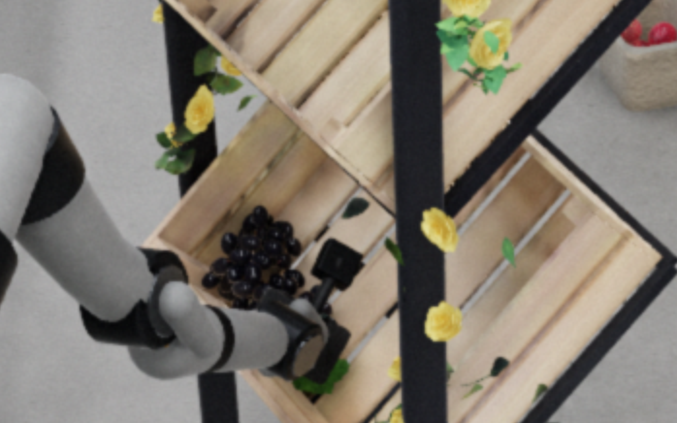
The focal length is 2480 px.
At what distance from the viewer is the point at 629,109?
3.69 m

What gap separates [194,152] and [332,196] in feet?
0.58

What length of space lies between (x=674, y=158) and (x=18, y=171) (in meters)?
1.83

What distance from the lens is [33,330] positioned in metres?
3.35

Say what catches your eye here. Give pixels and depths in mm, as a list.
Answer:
- black grapes [264,249]: 2731 mm

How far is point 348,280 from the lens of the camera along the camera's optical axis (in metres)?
2.59

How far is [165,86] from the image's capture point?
375.4 centimetres

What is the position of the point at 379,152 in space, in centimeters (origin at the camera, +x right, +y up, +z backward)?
(3.6, 5.3, -220.6)

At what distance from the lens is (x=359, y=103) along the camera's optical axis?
7.801 feet

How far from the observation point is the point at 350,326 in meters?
2.72

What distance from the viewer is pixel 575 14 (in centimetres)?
224.6

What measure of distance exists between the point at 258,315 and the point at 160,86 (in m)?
1.43

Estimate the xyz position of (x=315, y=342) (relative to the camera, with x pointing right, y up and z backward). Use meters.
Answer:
(-0.023, -0.128, -2.428)

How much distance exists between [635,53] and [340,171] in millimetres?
909

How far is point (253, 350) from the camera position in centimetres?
233.2
